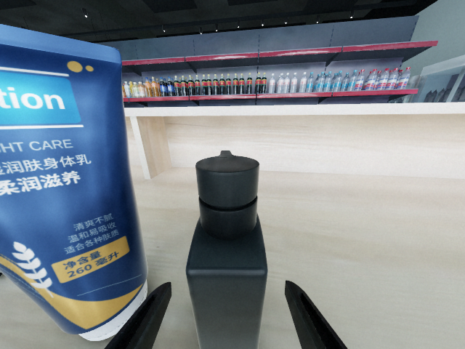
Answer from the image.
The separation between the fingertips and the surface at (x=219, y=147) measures 40.6cm.
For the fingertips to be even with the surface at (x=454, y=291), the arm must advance 4.9cm.
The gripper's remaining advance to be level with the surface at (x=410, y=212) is 17.0cm.
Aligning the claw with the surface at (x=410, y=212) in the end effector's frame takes 31.8cm right and 2.8cm down.
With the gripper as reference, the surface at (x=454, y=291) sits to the right.
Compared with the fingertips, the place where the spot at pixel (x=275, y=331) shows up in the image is lower.
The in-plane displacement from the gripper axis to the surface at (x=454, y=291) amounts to 21.7cm right and 5.5cm down.
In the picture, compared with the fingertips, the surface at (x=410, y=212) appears higher.
